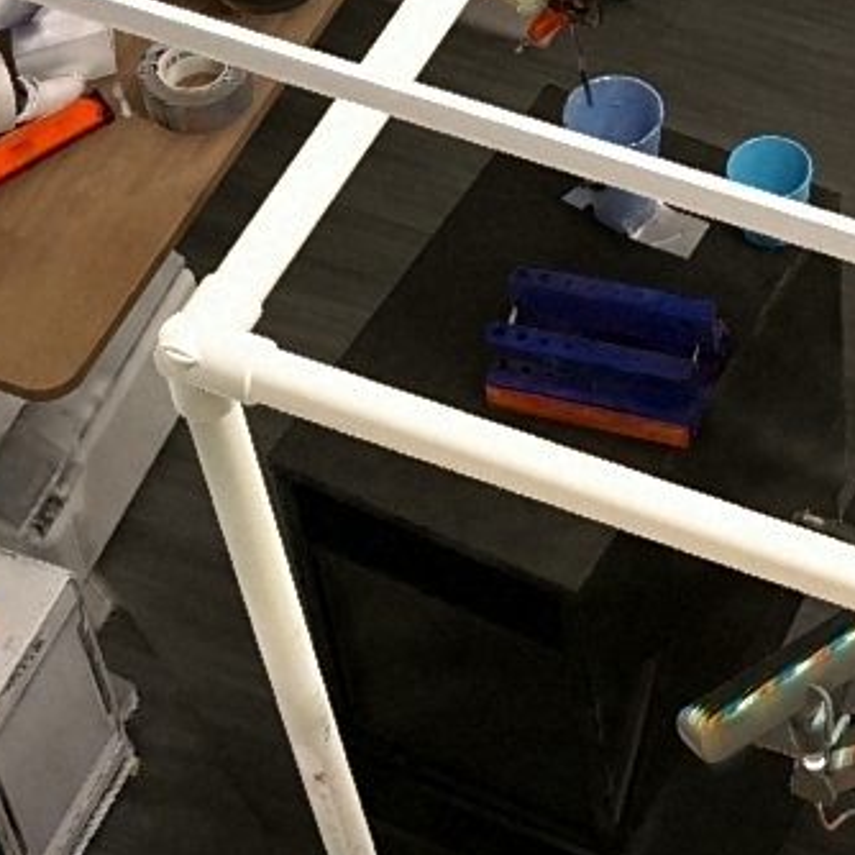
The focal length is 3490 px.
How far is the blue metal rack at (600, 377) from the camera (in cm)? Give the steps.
Actual size ≈ 20.8 cm
Edges: (489, 329), (714, 377)
Apparent size = sqrt((714 - 489)^2 + (377 - 329)^2) = 230 px
Distance = focal length * actual size / apparent size = 3490 * 20.8 / 230 = 315.6 cm
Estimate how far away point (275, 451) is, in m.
3.091
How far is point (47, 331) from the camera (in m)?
3.506
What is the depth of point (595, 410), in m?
3.071
